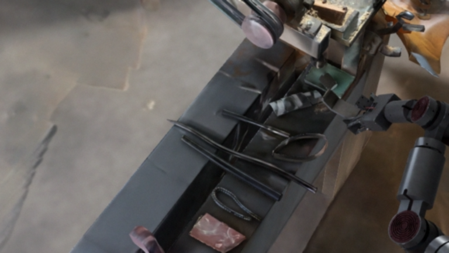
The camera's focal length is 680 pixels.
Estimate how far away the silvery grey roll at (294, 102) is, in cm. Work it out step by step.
Physical size ≈ 14.1 cm
Opposite edges: (273, 109), (320, 94)
Apparent size = √((320 - 273)² + (109 - 94)²) = 49 px
Depth = focal length × physical size / apparent size = 680 × 14.1 / 49 = 195.7 cm
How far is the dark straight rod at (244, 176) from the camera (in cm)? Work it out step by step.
Physical size ≈ 32.3 cm
Opposite edges: (181, 138), (281, 198)
Apparent size = √((281 - 181)² + (198 - 138)²) = 117 px
Depth = focal length × physical size / apparent size = 680 × 32.3 / 117 = 187.7 cm
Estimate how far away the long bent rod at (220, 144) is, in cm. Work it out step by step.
Physical size ≈ 46.5 cm
Opposite edges: (166, 119), (317, 190)
Apparent size = √((317 - 166)² + (190 - 119)²) = 167 px
Depth = focal length × physical size / apparent size = 680 × 46.5 / 167 = 189.3 cm
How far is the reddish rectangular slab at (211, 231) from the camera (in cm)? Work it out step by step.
Physical size ≈ 12.2 cm
Opposite edges: (196, 222), (235, 246)
Apparent size = √((235 - 196)² + (246 - 222)²) = 46 px
Depth = focal length × physical size / apparent size = 680 × 12.2 / 46 = 180.3 cm
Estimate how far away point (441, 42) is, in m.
1.99
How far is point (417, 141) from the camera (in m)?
1.40
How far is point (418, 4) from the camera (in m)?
2.03
